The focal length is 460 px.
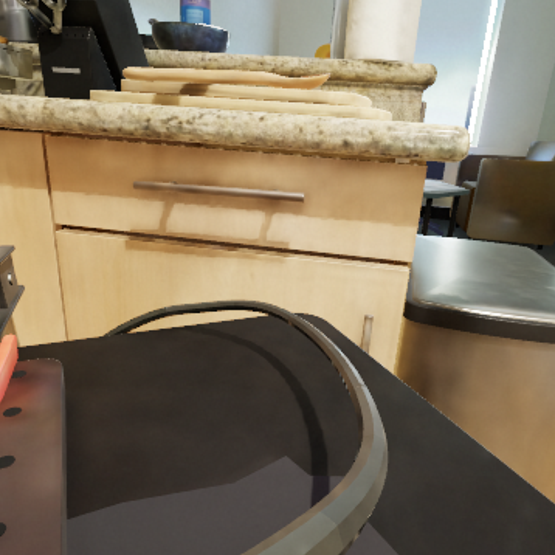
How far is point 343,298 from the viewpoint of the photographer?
0.562 metres

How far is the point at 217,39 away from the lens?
3.397ft

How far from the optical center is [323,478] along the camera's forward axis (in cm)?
14.2

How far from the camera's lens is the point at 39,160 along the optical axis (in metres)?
0.598

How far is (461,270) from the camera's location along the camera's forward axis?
0.681 meters

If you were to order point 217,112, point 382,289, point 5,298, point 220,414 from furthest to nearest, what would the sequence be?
1. point 382,289
2. point 217,112
3. point 5,298
4. point 220,414

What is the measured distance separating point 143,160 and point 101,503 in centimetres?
49.3

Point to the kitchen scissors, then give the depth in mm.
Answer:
(58, 16), 763 mm

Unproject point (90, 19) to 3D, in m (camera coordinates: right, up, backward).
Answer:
(-0.303, 0.427, -0.784)

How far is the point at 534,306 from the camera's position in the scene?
1.810ft

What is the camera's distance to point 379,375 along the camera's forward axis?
0.208 m

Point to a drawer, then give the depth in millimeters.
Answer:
[290, 203], 544 millimeters

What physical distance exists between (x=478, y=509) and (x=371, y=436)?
82 mm

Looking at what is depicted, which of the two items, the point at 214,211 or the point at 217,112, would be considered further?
the point at 214,211

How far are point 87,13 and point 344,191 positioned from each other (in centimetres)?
56.9

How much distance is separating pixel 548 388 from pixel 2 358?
580 millimetres

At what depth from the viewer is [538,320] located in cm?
52.0

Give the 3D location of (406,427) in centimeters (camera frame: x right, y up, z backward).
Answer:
(5.1, -5.8, -17.2)
